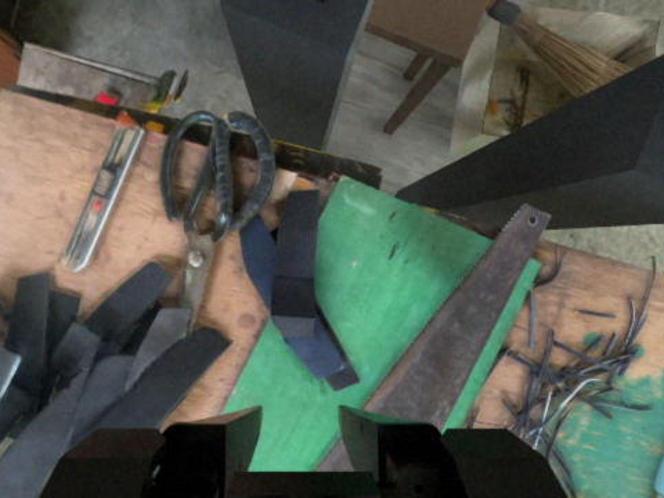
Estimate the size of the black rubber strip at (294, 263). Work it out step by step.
Physical size ≈ 14.3 cm
Edges: (291, 337), (298, 191)
Size in pixels = √((298 − 291)² + (337 − 191)²) = 146 px
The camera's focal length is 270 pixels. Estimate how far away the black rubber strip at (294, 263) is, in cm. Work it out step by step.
Distance = focal length × physical size / size in pixels = 270 × 14.3 / 146 = 26.4 cm
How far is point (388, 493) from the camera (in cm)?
10.0
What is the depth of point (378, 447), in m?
0.119
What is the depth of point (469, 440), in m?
0.107
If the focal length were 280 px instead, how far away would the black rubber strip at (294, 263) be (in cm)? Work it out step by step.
Distance = focal length × physical size / size in pixels = 280 × 14.3 / 146 = 27.4 cm
